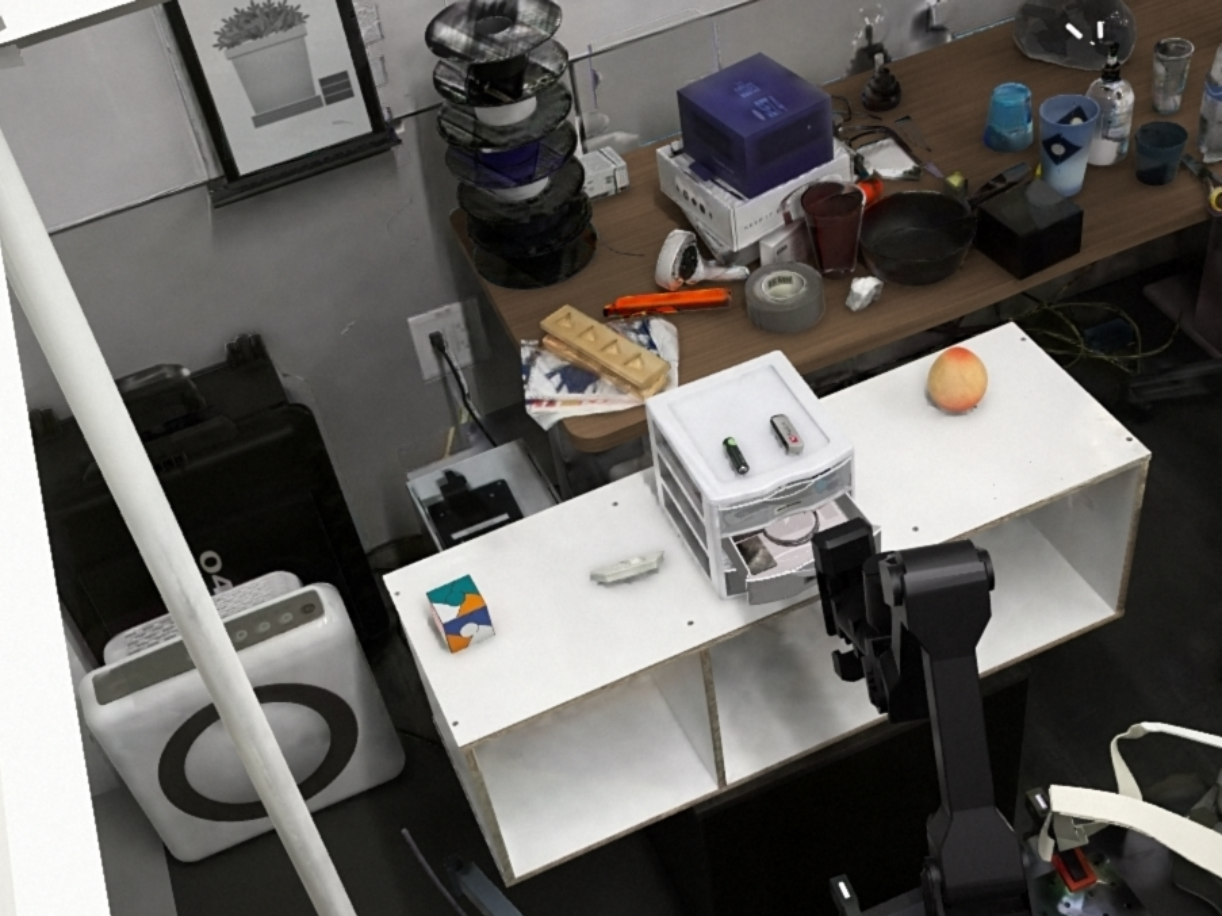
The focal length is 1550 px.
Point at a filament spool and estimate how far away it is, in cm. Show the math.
Pixel: (489, 129)
Edges: (437, 124), (572, 102)
Apparent span = √((572 − 437)² + (124 − 102)²) = 137 px
True span ≈ 20.2 cm
Distance from the camera = focal length × true span ÷ apparent span = 1550 × 20.2 ÷ 137 = 228.5 cm
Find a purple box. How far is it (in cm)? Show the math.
Pixel: (767, 121)
Edges: (688, 156), (826, 92)
Apparent span = √((826 − 688)² + (156 − 92)²) = 152 px
True span ≈ 23.1 cm
Distance from the camera = focal length × true span ÷ apparent span = 1550 × 23.1 ÷ 152 = 235.6 cm
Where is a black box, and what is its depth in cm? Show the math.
Pixel: (1038, 214)
Edges: (980, 251), (1078, 205)
Apparent span = √((1078 − 980)² + (251 − 205)²) = 108 px
True span ≈ 15.0 cm
Distance from the camera = focal length × true span ÷ apparent span = 1550 × 15.0 ÷ 108 = 215.3 cm
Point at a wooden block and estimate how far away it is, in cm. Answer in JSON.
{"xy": [625, 370], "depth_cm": 219.7}
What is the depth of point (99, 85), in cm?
228.7
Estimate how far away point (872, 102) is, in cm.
259.9
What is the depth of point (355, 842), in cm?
263.3
